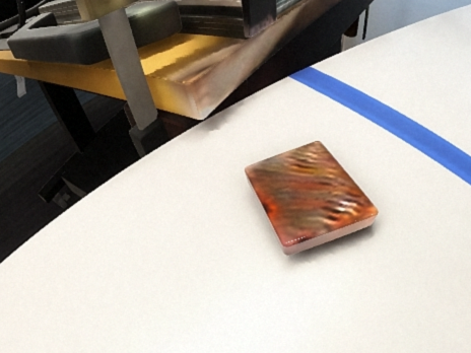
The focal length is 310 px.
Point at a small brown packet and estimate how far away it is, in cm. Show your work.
Location: (329, 198)
Edge pixels: (263, 213), (352, 179)
Size in the image = sqrt((352 - 263)^2 + (213 - 179)^2) = 95 px
Physical size ≈ 4.2 cm
Distance from the camera = focal length * physical size / size in the image = 310 * 4.2 / 95 = 13.7 cm
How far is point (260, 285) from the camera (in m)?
0.118
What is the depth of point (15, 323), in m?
0.101
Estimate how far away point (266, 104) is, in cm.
19.2
